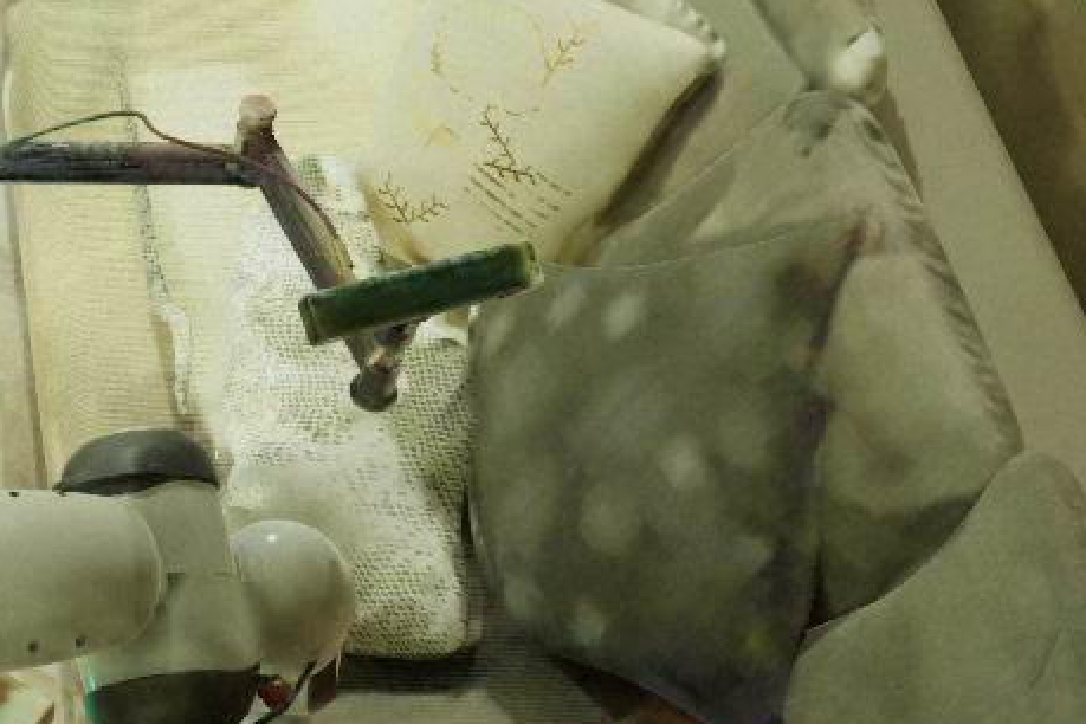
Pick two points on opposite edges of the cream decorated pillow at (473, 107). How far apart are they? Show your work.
Actual size ≈ 28.3 cm
Endpoints: (395, 64), (617, 187)
Apparent size = √((617 − 395)² + (187 − 64)²) = 254 px
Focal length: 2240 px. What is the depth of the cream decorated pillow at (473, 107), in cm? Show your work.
Depth = focal length × actual size / apparent size = 2240 × 28.3 / 254 = 249.6 cm
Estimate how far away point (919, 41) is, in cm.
260.4
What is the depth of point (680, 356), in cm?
219.9
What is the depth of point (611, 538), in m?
2.197
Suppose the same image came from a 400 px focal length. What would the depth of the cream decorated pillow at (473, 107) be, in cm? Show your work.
Depth = focal length × actual size / apparent size = 400 × 28.3 / 254 = 44.6 cm
